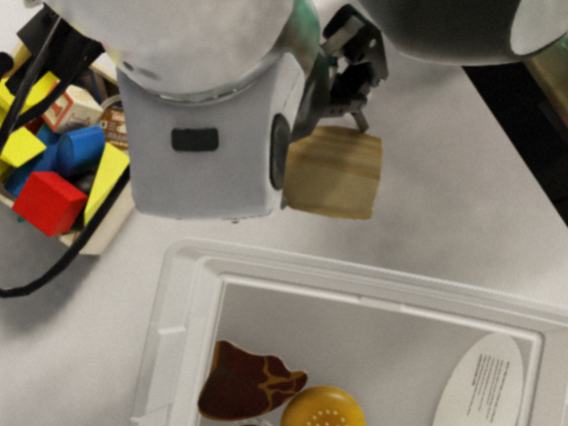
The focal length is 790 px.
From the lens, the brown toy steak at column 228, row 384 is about 26in away.
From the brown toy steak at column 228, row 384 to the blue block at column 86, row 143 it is 9in.
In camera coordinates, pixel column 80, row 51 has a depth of 15in.
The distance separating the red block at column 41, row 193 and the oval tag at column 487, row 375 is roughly 15in.
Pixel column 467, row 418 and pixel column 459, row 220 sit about 6in from each other.
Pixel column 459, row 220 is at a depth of 26in.
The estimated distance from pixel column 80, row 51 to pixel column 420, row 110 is 14in.
